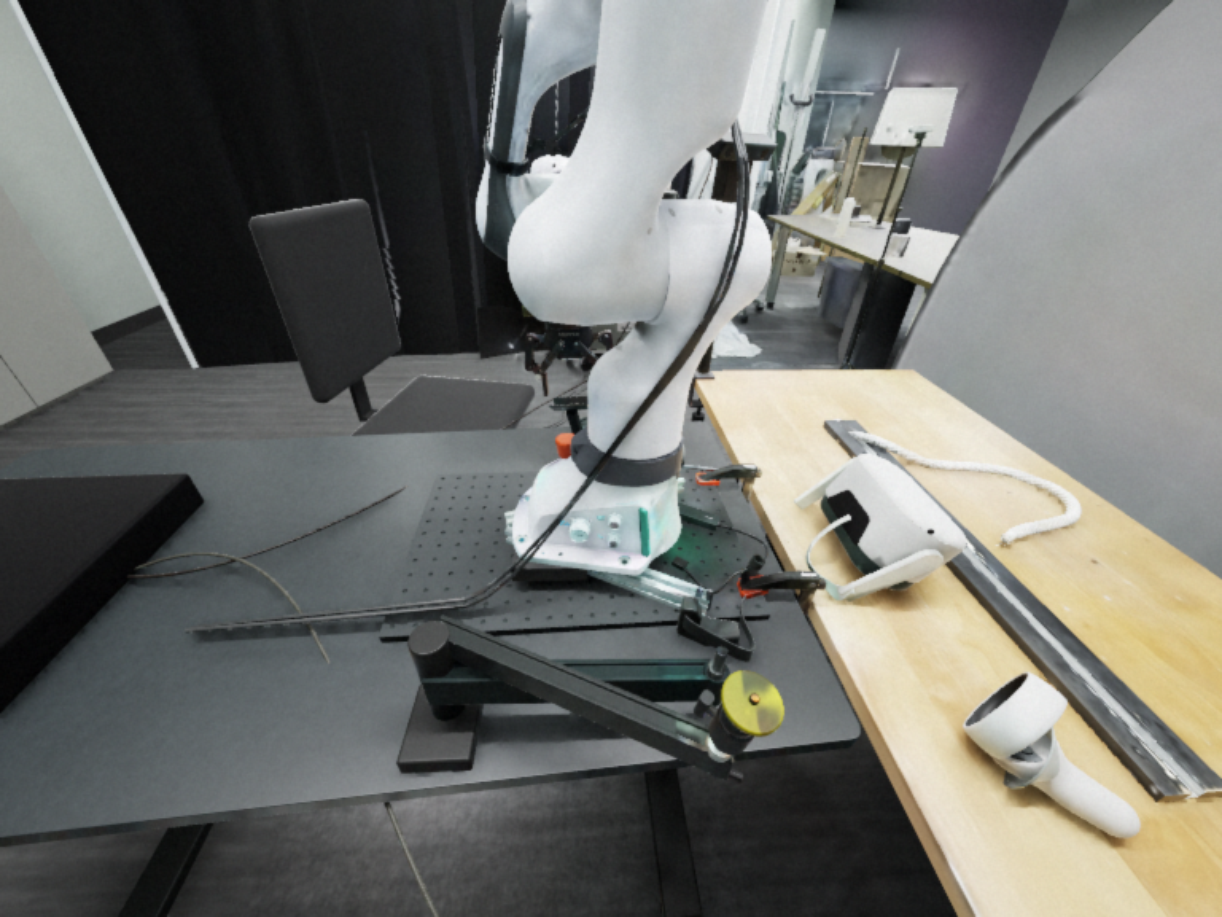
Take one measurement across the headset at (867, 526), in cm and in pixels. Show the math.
Real size ≈ 19.2 cm
Opposite edges: (830, 473), (910, 585)
Size in pixels = √((910 - 830)² + (585 - 473)²) = 138 px
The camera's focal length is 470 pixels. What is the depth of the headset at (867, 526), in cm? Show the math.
Distance from the camera = focal length · real size / size in pixels = 470 · 19.2 / 138 = 65.4 cm
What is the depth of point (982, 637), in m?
0.565
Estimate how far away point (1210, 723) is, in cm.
48.6
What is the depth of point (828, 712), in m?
0.478
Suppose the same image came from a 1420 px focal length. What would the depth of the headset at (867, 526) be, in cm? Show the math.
Distance from the camera = focal length · real size / size in pixels = 1420 · 19.2 / 138 = 197.6 cm
